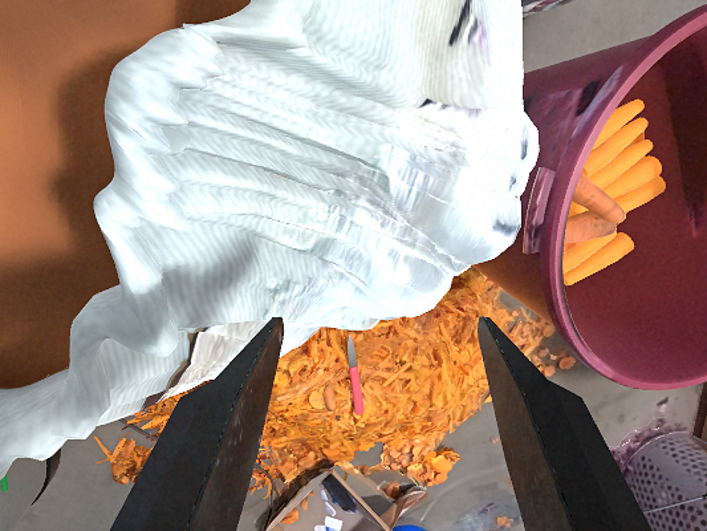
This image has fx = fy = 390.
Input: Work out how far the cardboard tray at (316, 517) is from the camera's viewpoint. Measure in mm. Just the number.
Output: 1080
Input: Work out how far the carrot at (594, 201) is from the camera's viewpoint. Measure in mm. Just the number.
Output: 577
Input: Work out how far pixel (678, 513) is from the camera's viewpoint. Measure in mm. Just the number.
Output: 1108
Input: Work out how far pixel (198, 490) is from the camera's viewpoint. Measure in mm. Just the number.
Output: 64
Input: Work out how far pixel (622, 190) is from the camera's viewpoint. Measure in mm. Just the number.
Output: 642
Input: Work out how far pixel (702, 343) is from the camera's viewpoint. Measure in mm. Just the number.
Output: 524
